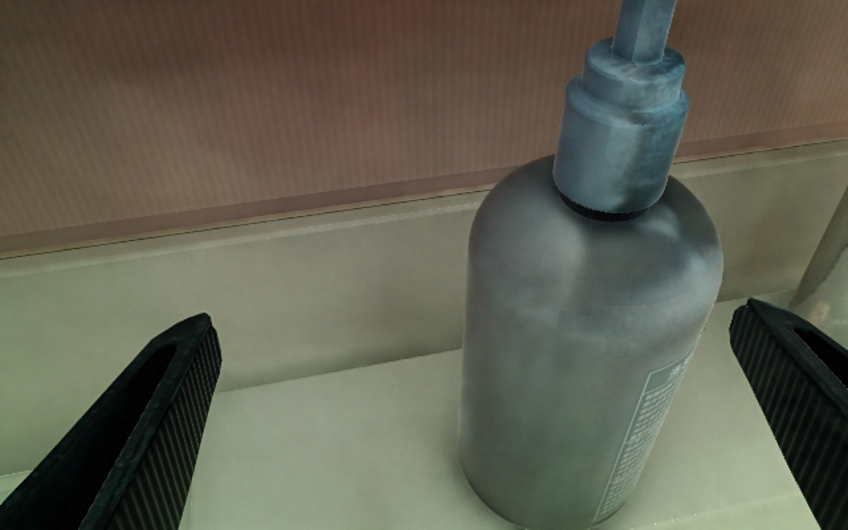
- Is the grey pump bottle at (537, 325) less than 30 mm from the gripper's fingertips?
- nope
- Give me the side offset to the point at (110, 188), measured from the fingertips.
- left 131 mm
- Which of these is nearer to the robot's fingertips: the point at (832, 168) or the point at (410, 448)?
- the point at (410, 448)
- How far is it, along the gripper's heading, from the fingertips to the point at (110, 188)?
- 146 mm
